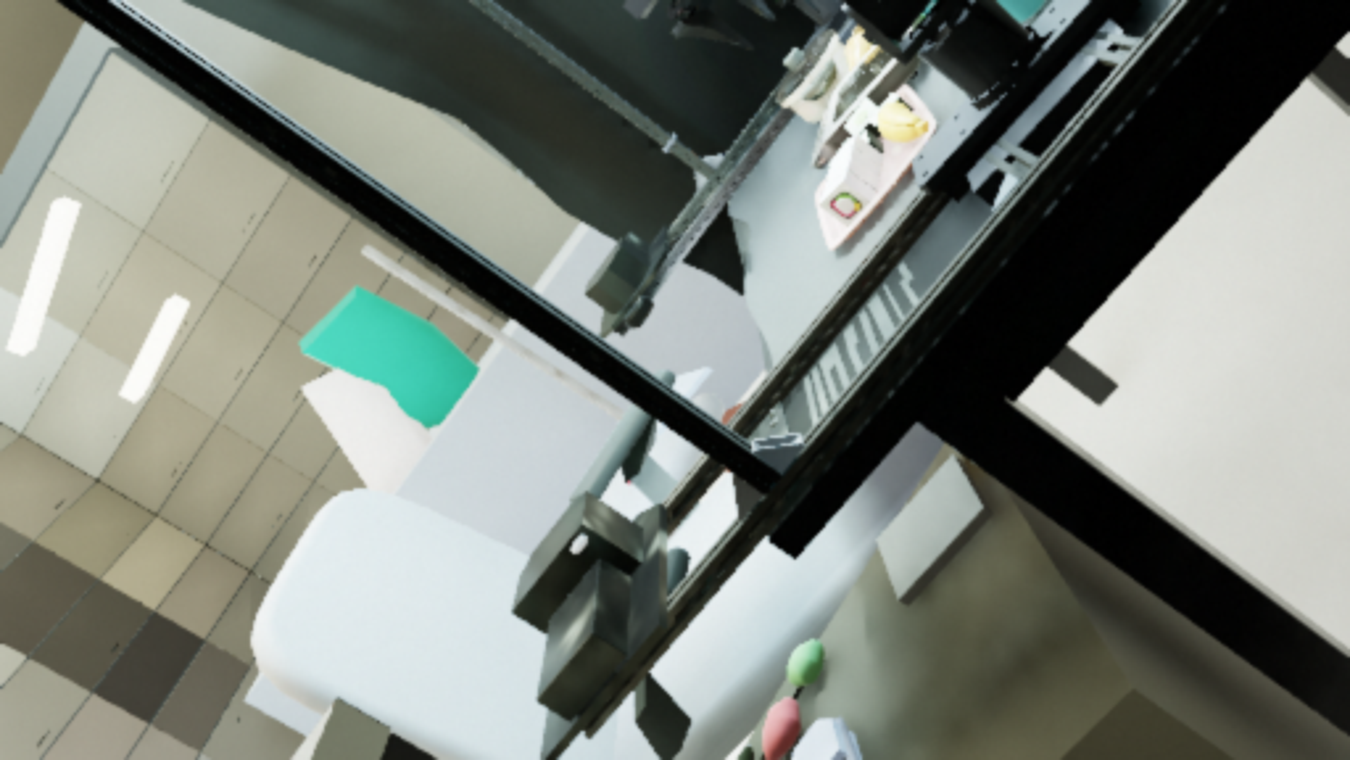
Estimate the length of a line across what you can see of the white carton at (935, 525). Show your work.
Physical size ≈ 11.4 cm
Opposite edges: (888, 576), (975, 482)
Size in pixels = √((975 - 888)² + (576 - 482)²) = 128 px
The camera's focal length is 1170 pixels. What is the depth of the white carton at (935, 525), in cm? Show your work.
Depth = focal length × physical size / size in pixels = 1170 × 11.4 / 128 = 104.2 cm
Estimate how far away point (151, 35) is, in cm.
70.9
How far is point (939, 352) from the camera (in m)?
0.775
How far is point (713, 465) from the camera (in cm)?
100.3
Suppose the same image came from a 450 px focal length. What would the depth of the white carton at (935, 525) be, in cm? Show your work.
Depth = focal length × physical size / size in pixels = 450 × 11.4 / 128 = 40.1 cm
